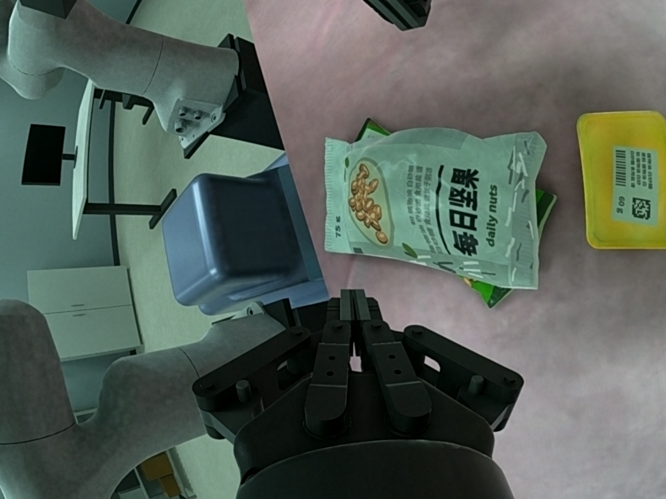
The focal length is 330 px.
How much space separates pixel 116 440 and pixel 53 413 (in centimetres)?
6.4

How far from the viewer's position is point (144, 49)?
370 mm

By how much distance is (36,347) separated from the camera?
0.646 ft

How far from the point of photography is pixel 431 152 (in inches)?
8.47

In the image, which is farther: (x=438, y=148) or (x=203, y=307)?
(x=203, y=307)

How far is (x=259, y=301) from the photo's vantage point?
1.483 feet

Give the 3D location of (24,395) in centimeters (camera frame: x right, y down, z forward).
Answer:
(-25.5, 12.1, 16.7)

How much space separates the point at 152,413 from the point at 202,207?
1.159ft

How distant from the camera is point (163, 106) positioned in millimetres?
474

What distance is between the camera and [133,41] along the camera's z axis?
353 mm

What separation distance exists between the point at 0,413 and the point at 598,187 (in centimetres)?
47.7

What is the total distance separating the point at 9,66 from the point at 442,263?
0.613 meters

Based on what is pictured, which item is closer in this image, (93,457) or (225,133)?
(93,457)

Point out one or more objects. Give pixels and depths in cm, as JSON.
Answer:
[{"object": "snack bag", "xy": [427, 214], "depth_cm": 22.1}]

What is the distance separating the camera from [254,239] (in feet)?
1.855

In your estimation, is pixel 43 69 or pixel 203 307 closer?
pixel 43 69

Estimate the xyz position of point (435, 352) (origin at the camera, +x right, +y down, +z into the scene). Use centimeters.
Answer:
(4.2, 4.2, 12.6)

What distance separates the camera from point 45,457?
6.29 inches
